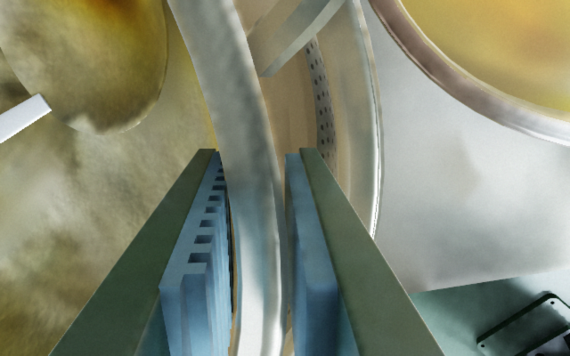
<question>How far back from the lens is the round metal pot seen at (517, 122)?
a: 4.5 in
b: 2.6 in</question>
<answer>a: 4.5 in</answer>
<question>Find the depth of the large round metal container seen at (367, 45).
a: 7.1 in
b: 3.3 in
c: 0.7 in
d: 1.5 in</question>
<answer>b: 3.3 in</answer>
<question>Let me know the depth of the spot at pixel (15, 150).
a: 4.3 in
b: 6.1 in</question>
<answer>b: 6.1 in</answer>
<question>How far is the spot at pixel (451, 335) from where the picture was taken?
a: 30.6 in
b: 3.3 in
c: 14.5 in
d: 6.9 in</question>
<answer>a: 30.6 in</answer>
